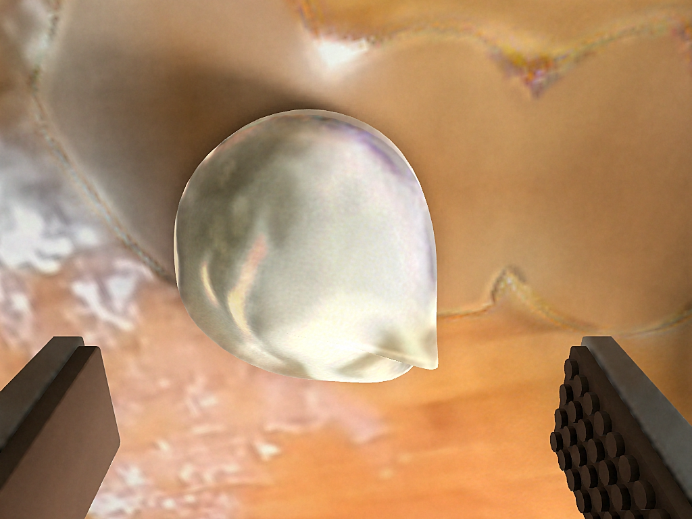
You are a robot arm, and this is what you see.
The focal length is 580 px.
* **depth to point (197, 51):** 13.1 cm.
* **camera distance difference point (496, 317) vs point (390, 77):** 2.8 cm.
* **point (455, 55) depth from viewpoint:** 13.1 cm.
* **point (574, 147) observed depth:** 14.0 cm.
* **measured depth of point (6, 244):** 15.1 cm.
